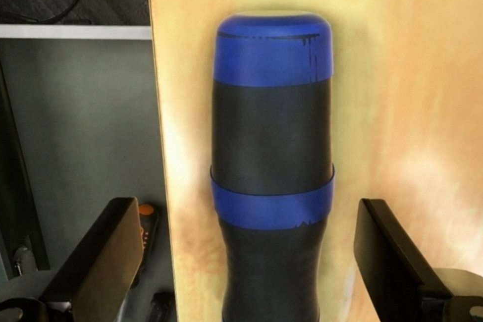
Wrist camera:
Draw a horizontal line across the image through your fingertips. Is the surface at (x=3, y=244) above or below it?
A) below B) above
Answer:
A
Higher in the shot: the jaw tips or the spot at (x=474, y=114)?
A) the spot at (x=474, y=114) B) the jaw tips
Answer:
A
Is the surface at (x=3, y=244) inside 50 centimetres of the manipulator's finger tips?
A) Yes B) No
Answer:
A
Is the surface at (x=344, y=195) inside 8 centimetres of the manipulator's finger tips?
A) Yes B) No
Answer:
A
